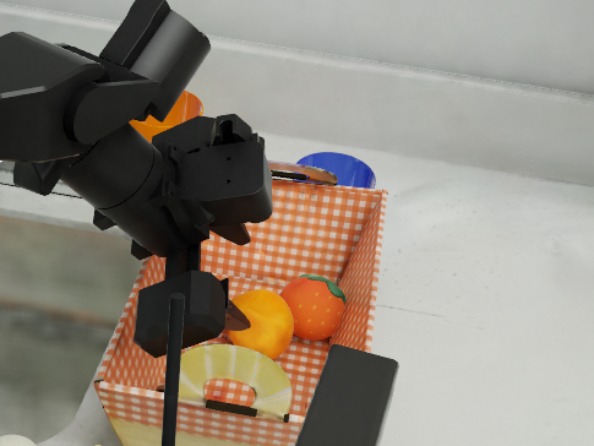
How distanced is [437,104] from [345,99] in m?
0.098

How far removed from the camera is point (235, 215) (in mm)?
631

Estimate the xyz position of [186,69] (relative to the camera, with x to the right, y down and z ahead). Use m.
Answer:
(-0.072, -0.101, 0.616)

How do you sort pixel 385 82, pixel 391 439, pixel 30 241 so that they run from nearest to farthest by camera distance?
pixel 391 439
pixel 30 241
pixel 385 82

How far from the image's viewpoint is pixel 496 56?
984 mm

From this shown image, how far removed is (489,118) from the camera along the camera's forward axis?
1.006 metres

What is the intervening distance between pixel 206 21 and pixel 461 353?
45.1cm

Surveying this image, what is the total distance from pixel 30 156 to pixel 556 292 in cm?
54.8

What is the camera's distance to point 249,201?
0.620 m

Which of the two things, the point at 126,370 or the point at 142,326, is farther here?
the point at 126,370

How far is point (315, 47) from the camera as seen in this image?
3.313 feet

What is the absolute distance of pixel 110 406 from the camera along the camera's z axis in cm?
63.5

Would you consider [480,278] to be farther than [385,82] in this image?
No

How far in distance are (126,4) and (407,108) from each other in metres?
0.323

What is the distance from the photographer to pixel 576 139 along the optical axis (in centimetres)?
100.5

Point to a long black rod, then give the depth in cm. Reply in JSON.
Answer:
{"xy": [169, 398], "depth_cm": 30.3}

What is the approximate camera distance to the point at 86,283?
3.154 ft

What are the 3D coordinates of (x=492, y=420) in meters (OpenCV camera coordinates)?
(0.156, 0.157, 0.756)
